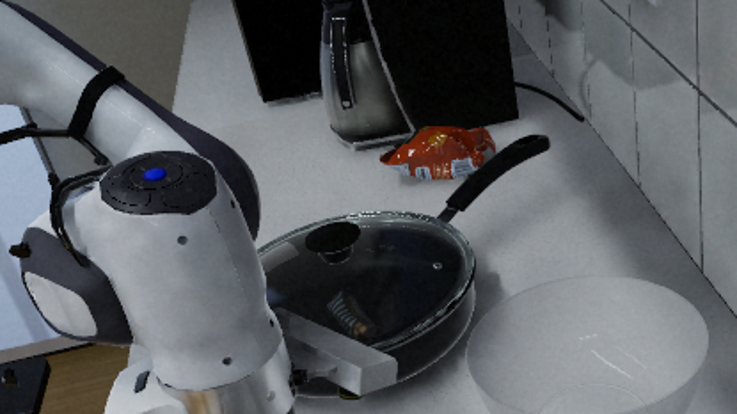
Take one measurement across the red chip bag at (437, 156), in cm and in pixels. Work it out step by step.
Actual size ~ 7.2 cm
Edge pixels: (437, 126), (437, 179)
Size in the image = 179 - 126 = 53 px
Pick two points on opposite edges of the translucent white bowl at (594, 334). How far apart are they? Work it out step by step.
Actual size ~ 19.9 cm
Edge pixels: (468, 370), (702, 370)
Size in the image = 702 - 468 = 234 px
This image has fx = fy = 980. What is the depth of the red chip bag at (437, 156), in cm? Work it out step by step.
Depth = focal length * actual size / size in the image = 980 * 7.2 / 53 = 133.1 cm
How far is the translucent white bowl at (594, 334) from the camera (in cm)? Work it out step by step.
Depth = focal length * actual size / size in the image = 980 * 19.9 / 234 = 83.3 cm
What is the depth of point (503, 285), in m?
1.081
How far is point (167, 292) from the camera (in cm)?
57.5
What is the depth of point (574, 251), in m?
1.109
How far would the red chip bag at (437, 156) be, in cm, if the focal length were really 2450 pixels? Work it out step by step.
Depth = focal length * actual size / size in the image = 2450 * 7.2 / 53 = 332.8 cm
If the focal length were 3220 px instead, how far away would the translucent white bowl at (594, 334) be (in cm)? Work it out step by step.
Depth = focal length * actual size / size in the image = 3220 * 19.9 / 234 = 273.8 cm
